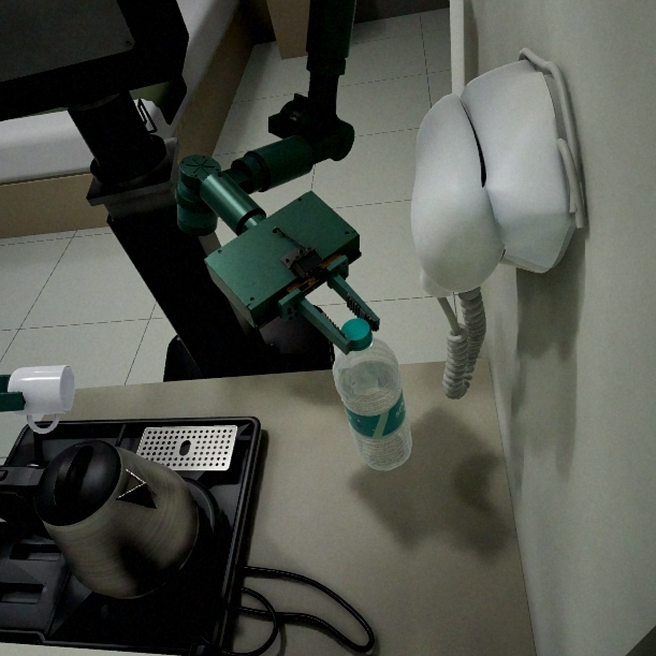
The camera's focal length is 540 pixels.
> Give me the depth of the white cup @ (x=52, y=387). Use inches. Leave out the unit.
28.7
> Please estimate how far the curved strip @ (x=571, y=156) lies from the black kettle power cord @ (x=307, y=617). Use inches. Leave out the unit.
23.3
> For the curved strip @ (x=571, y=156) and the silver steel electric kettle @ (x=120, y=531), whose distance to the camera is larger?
silver steel electric kettle
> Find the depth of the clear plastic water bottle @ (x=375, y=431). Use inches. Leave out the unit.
25.7
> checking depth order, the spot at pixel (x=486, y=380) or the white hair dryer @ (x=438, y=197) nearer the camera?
white hair dryer @ (x=438, y=197)
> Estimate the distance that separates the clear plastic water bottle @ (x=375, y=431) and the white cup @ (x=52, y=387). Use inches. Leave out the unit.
17.0
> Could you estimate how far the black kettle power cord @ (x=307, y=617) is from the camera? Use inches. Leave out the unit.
25.8
